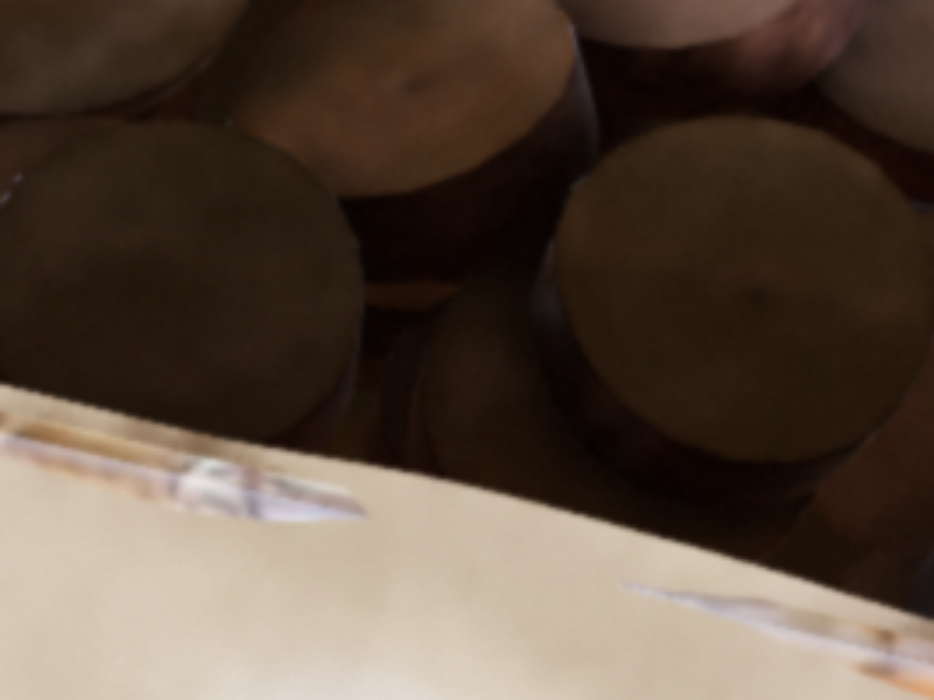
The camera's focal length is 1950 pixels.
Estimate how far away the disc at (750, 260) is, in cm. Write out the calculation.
True span ≈ 6.0 cm
Endpoints: (671, 500), (795, 126)
Span in pixels = √((795 − 671)² + (500 − 126)²) = 394 px
Depth = focal length × true span ÷ span in pixels = 1950 × 6.0 ÷ 394 = 29.7 cm
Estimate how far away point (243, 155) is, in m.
0.285
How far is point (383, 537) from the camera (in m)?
0.196
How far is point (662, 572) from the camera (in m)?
0.196
